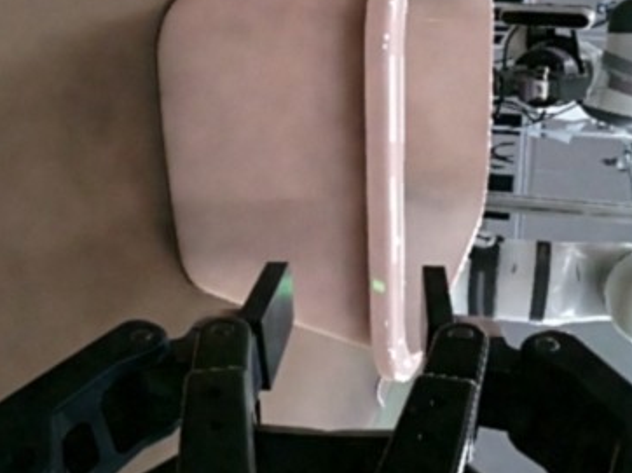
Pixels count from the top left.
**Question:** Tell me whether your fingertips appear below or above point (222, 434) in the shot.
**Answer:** Above.

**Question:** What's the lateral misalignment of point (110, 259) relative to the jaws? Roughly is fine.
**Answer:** Left 0.13 m.

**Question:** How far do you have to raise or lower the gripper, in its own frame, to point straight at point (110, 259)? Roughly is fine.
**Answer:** Down 0.03 m.

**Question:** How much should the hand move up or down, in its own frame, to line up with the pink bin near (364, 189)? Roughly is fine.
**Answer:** Up 0.01 m.

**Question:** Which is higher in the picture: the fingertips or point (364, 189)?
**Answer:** Point (364, 189).

